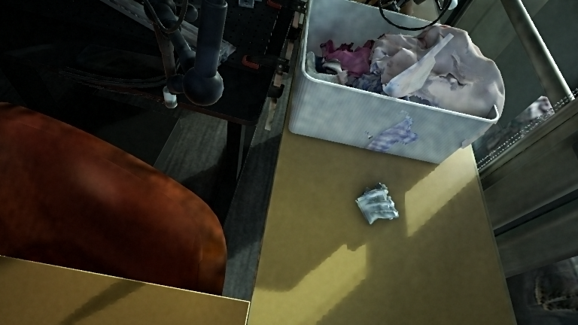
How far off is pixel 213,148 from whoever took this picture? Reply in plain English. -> Pixel 213,148 lies at roughly 149.6 centimeters from the camera.
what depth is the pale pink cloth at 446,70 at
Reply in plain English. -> The distance between the lens and the pale pink cloth at 446,70 is 59.7 centimeters.
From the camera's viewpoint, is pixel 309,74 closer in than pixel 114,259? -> yep
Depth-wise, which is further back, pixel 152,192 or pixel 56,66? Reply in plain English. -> Looking at pixel 152,192 and pixel 56,66, the one further back is pixel 56,66.
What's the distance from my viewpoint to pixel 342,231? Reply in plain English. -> The scene depth at pixel 342,231 is 56.8 centimeters.
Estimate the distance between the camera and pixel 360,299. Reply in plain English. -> The distance from the camera to pixel 360,299 is 50.9 centimeters.
